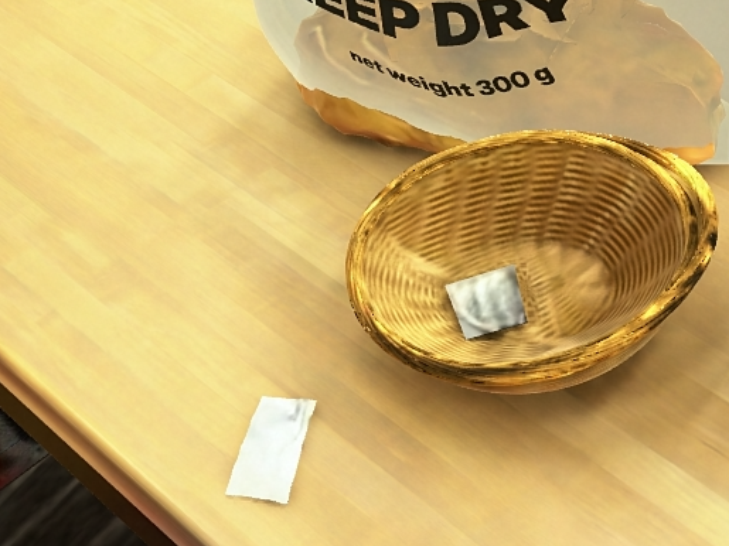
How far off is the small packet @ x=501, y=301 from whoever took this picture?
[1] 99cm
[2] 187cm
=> [1] 99cm
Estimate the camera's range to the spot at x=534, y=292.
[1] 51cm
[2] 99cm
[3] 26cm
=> [2] 99cm
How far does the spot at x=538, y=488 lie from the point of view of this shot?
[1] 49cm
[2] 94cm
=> [2] 94cm
